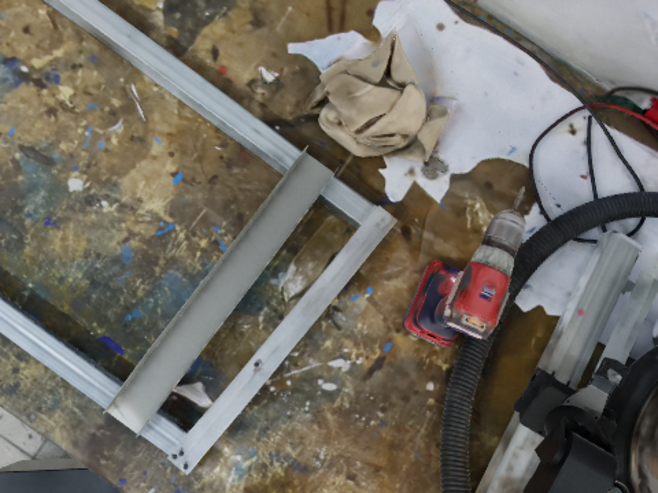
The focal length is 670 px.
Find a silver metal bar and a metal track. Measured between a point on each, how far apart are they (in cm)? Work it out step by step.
Silver metal bar: pixel (283, 333), depth ≈ 91.9 cm
Metal track: pixel (287, 206), depth ≈ 95.0 cm
Difference across the image ≈ 17.8 cm
Depth difference = 95.0 - 91.9 = 3.1 cm
Distance = √(difference across the image² + depth difference²) = √(17.8² + 3.1²) = 18.1 cm
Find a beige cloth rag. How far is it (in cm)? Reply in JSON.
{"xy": [362, 91], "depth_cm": 92.8}
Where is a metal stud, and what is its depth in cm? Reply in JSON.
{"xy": [570, 333], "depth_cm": 94.8}
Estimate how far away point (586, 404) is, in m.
0.821
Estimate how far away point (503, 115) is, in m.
1.058
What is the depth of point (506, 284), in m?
0.776
